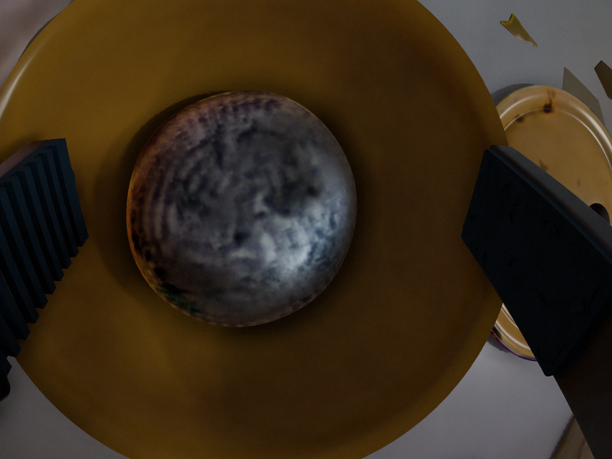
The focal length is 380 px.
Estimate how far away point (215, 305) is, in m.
0.118
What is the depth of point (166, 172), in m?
0.112
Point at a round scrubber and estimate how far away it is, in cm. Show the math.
Pixel: (254, 161)
Opposite edges: (241, 90), (241, 326)
Span in pixels = 326 − 90 = 236 px
True span ≈ 7.8 cm
Distance from the camera = focal length × true span / span in pixels = 380 × 7.8 / 236 = 12.6 cm
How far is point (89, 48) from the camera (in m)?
0.090
